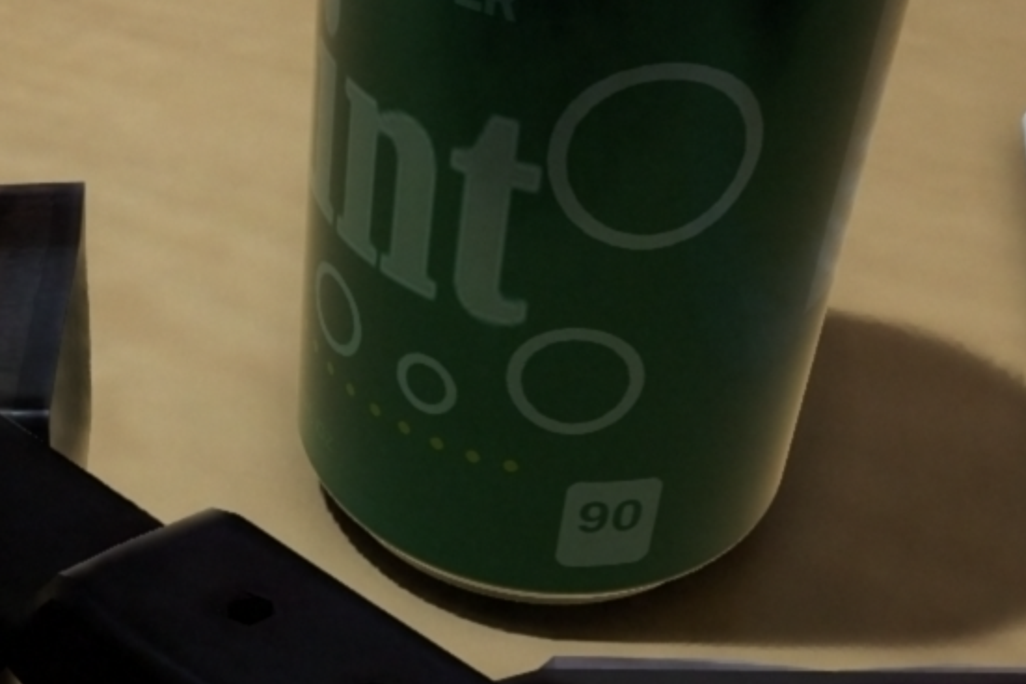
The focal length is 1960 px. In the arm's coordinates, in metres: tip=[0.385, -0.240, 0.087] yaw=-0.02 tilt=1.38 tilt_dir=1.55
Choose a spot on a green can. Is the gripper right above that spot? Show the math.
Green can: at (550, 420)
Where the gripper would land: (513, 662)
Gap right in the image ≈ 0.001 m
Gap up in the image ≈ 0.003 m
Image right, in the arm's axes = (cos(yaw), sin(yaw)) = (cos(-0.02), sin(-0.02)) = (1.000, -0.020)
Image up, in the arm's axes = (-sin(yaw), cos(yaw)) = (0.020, 1.000)
Move = gap right × image right + gap up × image up = 0.001 × (1.000, -0.020) + 0.003 × (0.020, 1.000) = (0.001, 0.003) m
Target = tip + move = (0.385, -0.240) + (0.001, 0.003) = (0.386, -0.237) m
Length of the move = √(0.001² + 0.003²) = 0.003 m
Lined up (within 0.02 m)? 0.003 < 0.02, so yes
